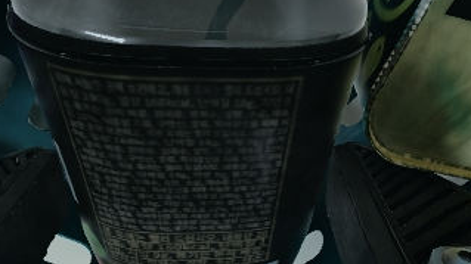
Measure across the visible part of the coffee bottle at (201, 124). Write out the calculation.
Actual span ≈ 5.5 cm
Edges: (47, 124), (340, 124)
Apparent span = 340 - 47 = 293 px
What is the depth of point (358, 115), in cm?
16.3
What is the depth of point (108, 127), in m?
0.07
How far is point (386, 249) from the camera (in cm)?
8.2
